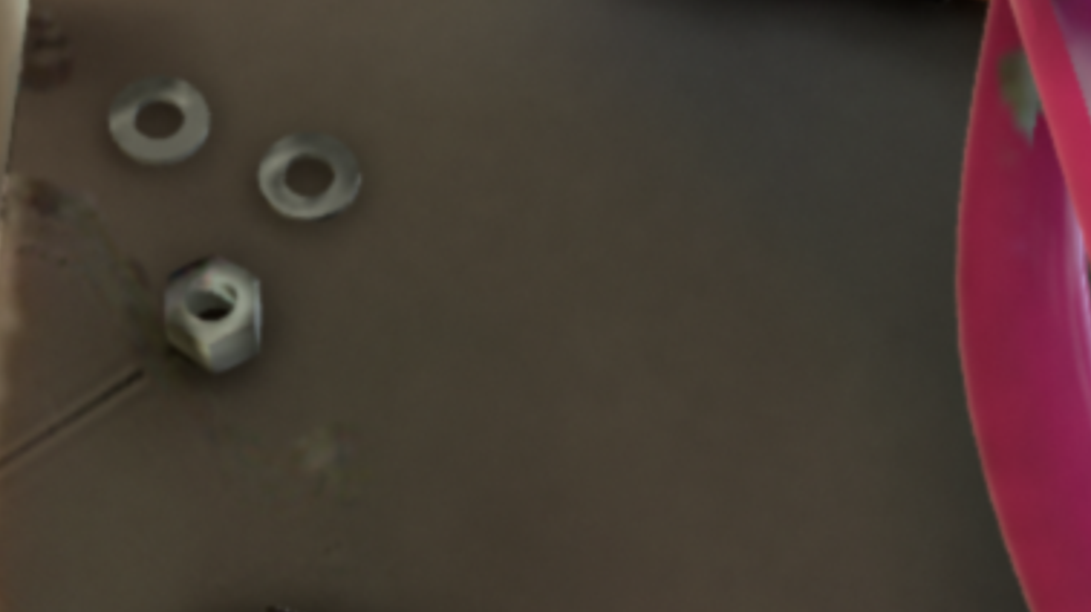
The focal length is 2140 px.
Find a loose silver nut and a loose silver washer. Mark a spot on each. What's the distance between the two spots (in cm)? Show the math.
Loose silver nut: pixel (217, 278), depth ≈ 46.7 cm
Loose silver washer: pixel (344, 183), depth ≈ 49.1 cm
Difference across the image ≈ 3.6 cm
Depth difference = 49.1 − 46.7 = 2.4 cm
Distance = √(difference across the image² + depth difference²) = √(3.6² + 2.4²) = 4.3 cm
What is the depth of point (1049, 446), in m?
0.24
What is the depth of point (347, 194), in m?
0.49
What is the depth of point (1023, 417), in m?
0.24
